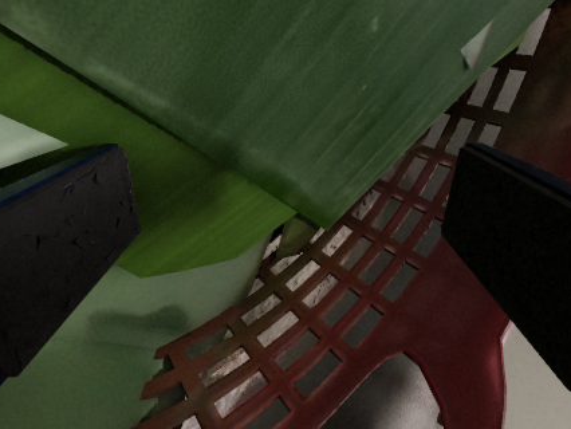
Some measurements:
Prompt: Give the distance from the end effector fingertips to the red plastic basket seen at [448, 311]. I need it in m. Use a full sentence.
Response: From the fingertips, the distance to the red plastic basket seen at [448, 311] comes to 0.116 meters.

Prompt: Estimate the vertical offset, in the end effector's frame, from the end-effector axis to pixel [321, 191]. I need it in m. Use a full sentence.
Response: For the arm to point straight at pixel [321, 191], its up/down shift in the gripper's own frame is 0.028 meters down.

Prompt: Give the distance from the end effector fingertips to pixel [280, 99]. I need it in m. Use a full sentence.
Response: From the fingertips, the distance to pixel [280, 99] comes to 0.038 meters.

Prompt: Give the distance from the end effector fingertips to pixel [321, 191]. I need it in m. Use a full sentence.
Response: From the fingertips, the distance to pixel [321, 191] comes to 0.077 meters.

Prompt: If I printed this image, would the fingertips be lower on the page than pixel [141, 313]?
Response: No.

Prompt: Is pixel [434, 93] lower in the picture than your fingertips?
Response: No.

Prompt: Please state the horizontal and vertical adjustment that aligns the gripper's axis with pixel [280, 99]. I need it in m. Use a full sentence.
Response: To center pixel [280, 99] on the tool axis, the gripper moves 0.003 meters left and 0.020 meters up.

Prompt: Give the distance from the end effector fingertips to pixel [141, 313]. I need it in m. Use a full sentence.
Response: From the fingertips, the distance to pixel [141, 313] comes to 0.090 meters.

